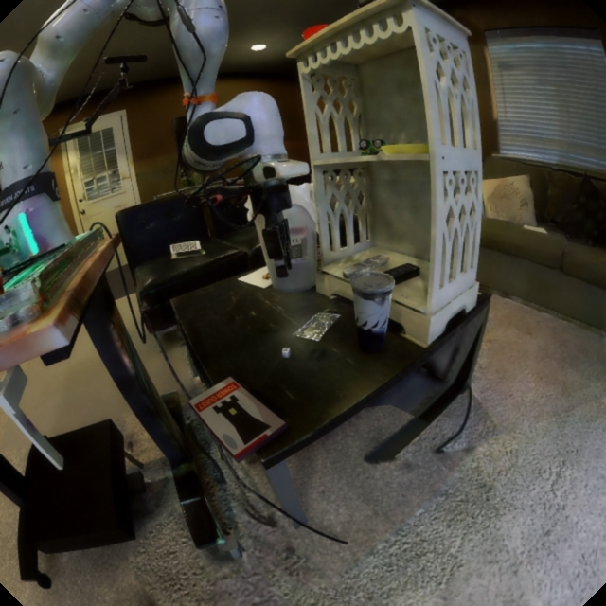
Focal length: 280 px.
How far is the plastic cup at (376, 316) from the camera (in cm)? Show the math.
Actual span ≈ 17.2 cm
Opposite edges: (370, 270), (381, 350)
Span in pixels = √((381 − 370)² + (350 − 270)²) = 81 px
Distance from the camera = focal length × actual span ÷ span in pixels = 280 × 17.2 ÷ 81 = 59.5 cm
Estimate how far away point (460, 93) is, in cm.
41.6
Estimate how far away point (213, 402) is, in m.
0.493
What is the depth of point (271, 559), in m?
0.493
